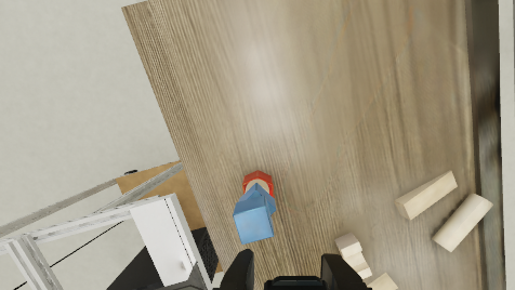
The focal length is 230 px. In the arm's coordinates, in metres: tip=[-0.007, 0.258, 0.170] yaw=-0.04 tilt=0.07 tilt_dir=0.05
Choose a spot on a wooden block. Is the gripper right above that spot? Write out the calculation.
Wooden block: pixel (445, 184)
Spot straight below the gripper: (275, 193)
Offset right in the picture ≈ 0.252 m
Offset up in the picture ≈ 0.012 m
Picture right, in the arm's axes = (cos(yaw), sin(yaw)) = (cos(-0.04), sin(-0.04)) = (0.999, -0.040)
Picture up, in the arm's axes = (-sin(yaw), cos(yaw)) = (0.040, 0.999)
Move = offset right · picture right + offset up · picture up = 0.252 · (0.999, -0.040) + 0.012 · (0.040, 0.999) = (0.252, 0.002) m
Target = tip + move = (-0.007, 0.258) + (0.252, 0.002) = (0.245, 0.260) m
Distance to move = √(0.252² + 0.002²) = 0.252 m
Lined up (within 0.02 m)? 0.252 ≥ 0.02, so no
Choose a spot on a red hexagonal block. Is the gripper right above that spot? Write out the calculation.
Red hexagonal block: pixel (260, 176)
Spot straight below the gripper: (275, 193)
Offset right in the picture ≈ -0.020 m
Offset up in the picture ≈ 0.035 m
Picture right, in the arm's axes = (cos(yaw), sin(yaw)) = (cos(-0.04), sin(-0.04)) = (0.999, -0.040)
Picture up, in the arm's axes = (-sin(yaw), cos(yaw)) = (0.040, 0.999)
Move = offset right · picture right + offset up · picture up = -0.020 · (0.999, -0.040) + 0.035 · (0.040, 0.999) = (-0.019, 0.036) m
Target = tip + move = (-0.007, 0.258) + (-0.019, 0.036) = (-0.026, 0.294) m
Distance to move = √((-0.019)² + 0.036²) = 0.041 m
Lined up (within 0.02 m)? 0.041 ≥ 0.02, so no
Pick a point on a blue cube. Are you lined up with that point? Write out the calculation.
Blue cube: pixel (250, 229)
Spot straight below the gripper: (275, 193)
Offset right in the picture ≈ -0.029 m
Offset up in the picture ≈ 0.013 m, ignoring height (the point only appears below the landing spot because of the viewpoint)
Picture right, in the arm's axes = (cos(yaw), sin(yaw)) = (cos(-0.04), sin(-0.04)) = (0.999, -0.040)
Picture up, in the arm's axes = (-sin(yaw), cos(yaw)) = (0.040, 0.999)
Move = offset right · picture right + offset up · picture up = -0.029 · (0.999, -0.040) + 0.013 · (0.040, 0.999) = (-0.028, 0.014) m
Target = tip + move = (-0.007, 0.258) + (-0.028, 0.014) = (-0.035, 0.272) m
Distance to move = √((-0.028)² + 0.014²) = 0.031 m
Lined up (within 0.02 m)? 0.031 ≥ 0.02, so no
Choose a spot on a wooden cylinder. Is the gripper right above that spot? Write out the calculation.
Wooden cylinder: pixel (449, 239)
Spot straight below the gripper: (275, 193)
Offset right in the picture ≈ 0.256 m
Offset up in the picture ≈ -0.067 m
Picture right, in the arm's axes = (cos(yaw), sin(yaw)) = (cos(-0.04), sin(-0.04)) = (0.999, -0.040)
Picture up, in the arm's axes = (-sin(yaw), cos(yaw)) = (0.040, 0.999)
Move = offset right · picture right + offset up · picture up = 0.256 · (0.999, -0.040) + (-0.067) · (0.040, 0.999) = (0.253, -0.077) m
Target = tip + move = (-0.007, 0.258) + (0.253, -0.077) = (0.246, 0.181) m
Distance to move = √(0.253² + (-0.077)²) = 0.264 m
Lined up (within 0.02 m)? 0.264 ≥ 0.02, so no
